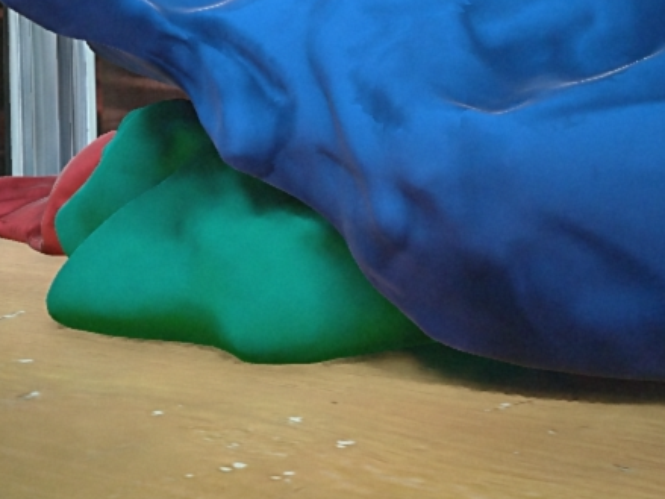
Q: how far between pixel 332,164 and pixel 88,172
(in centimeters) Tell me briefly.
A: From pixel 332,164 to pixel 88,172 it is 19.8 cm.
Q: Depth estimate for pixel 262,346, please. (in centimeters) Tell me briefly.
A: Pixel 262,346 is at a depth of 25.5 cm.
Q: Determine whether pixel 536,62 is positioned farther from the camera than pixel 88,172. (Y/N)
A: N
